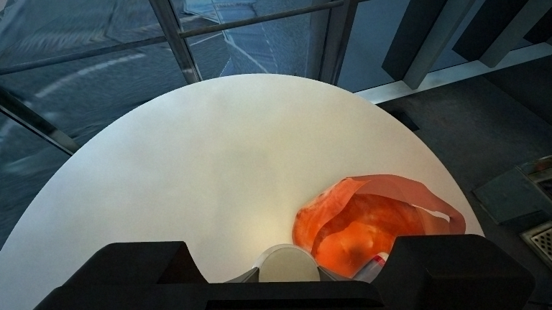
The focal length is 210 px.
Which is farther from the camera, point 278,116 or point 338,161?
point 278,116

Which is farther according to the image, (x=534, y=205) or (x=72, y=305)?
(x=534, y=205)

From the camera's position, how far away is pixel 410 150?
0.490 metres

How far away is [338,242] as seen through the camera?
38.3cm

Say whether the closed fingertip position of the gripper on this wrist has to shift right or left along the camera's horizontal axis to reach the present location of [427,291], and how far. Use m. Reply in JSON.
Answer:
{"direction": "right", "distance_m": 0.021}

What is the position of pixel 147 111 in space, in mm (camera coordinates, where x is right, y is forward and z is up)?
(-365, 601, 124)

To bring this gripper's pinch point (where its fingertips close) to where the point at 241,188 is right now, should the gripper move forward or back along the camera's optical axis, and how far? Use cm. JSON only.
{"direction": "forward", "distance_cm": 30.8}

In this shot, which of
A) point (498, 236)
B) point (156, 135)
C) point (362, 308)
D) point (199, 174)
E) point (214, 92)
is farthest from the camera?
point (498, 236)

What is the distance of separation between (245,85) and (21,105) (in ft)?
4.118

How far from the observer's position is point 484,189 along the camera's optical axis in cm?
144.0

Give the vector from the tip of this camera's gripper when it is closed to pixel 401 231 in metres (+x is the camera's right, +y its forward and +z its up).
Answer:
(0.214, 0.227, -0.054)

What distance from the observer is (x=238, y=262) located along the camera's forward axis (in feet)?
1.221

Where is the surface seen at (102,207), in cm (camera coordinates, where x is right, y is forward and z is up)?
(-36.3, 44.2, -10.9)

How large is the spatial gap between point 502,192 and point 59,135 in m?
2.741

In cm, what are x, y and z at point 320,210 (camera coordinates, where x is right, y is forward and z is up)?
(7.6, 36.5, -9.6)

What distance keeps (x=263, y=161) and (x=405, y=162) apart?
32.0 cm

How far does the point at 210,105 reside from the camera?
60.4 cm

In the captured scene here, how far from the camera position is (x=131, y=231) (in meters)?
0.411

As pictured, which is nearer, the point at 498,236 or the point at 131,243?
the point at 131,243

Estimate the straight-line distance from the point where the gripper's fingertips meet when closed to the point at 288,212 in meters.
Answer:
0.276

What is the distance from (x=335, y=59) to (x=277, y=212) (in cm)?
140.3

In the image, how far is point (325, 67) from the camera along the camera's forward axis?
166.1 centimetres

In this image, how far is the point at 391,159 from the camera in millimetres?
478

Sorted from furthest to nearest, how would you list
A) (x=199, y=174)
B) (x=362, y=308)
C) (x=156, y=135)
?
(x=156, y=135) → (x=199, y=174) → (x=362, y=308)

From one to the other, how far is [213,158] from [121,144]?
25.2 centimetres

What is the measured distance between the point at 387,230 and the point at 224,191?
1.072 ft

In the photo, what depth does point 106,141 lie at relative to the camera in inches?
21.40
